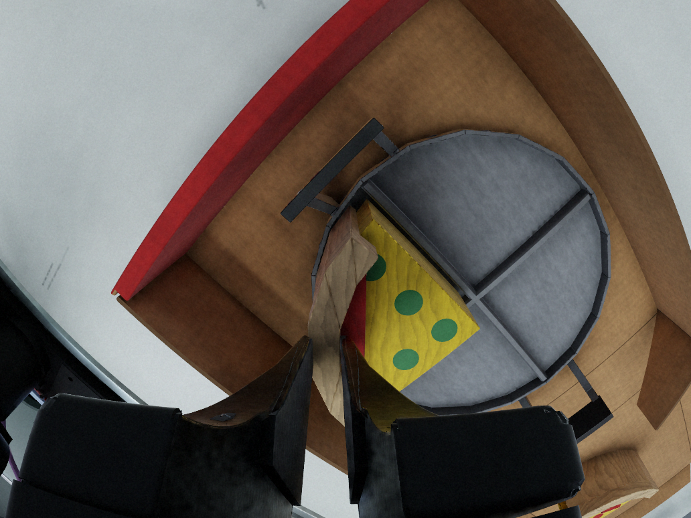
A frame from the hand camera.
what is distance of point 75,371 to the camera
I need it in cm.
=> The camera is 22.3 cm from point 75,371.
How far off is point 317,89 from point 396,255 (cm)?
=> It's about 7.1 cm.
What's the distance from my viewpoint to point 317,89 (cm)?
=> 13.2 cm, roughly.
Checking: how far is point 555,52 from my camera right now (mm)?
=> I'd say 112 mm.
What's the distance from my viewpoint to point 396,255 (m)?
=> About 0.143 m from the camera.
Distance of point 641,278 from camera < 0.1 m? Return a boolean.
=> False
